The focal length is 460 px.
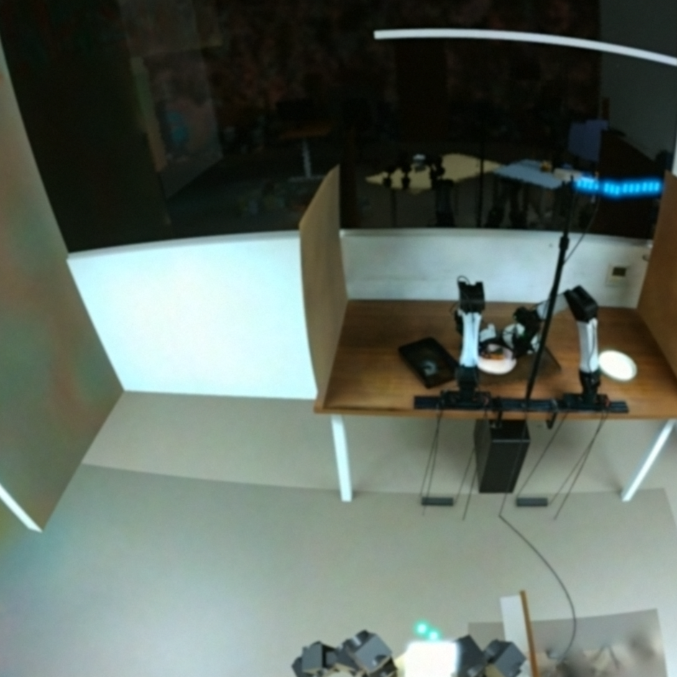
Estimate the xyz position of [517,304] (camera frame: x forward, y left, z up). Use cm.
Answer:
(226.3, -92.8, 18.5)

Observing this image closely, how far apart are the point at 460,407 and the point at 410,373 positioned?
0.946 feet

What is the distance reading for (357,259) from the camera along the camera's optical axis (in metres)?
2.279

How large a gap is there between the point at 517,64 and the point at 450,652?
6.784 feet

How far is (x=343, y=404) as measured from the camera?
70.54 inches

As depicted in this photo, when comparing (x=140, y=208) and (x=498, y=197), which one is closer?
(x=498, y=197)

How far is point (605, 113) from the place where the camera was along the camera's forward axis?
166.9 centimetres

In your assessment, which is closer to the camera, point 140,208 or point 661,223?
point 661,223

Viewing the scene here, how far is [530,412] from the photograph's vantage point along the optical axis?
5.444 ft

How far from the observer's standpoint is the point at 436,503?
2162 mm

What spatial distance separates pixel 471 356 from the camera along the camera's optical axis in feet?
5.284

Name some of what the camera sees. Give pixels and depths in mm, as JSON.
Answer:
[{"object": "black container", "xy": [431, 353], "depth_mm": 1994}]

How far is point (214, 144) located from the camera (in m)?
2.031

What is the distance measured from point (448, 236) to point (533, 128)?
2.180 feet

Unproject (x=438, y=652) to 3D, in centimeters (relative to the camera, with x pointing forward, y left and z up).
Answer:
(76.9, -21.7, -62.9)

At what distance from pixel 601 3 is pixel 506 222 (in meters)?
1.169

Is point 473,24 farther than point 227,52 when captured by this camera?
No

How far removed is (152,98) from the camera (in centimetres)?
189.9
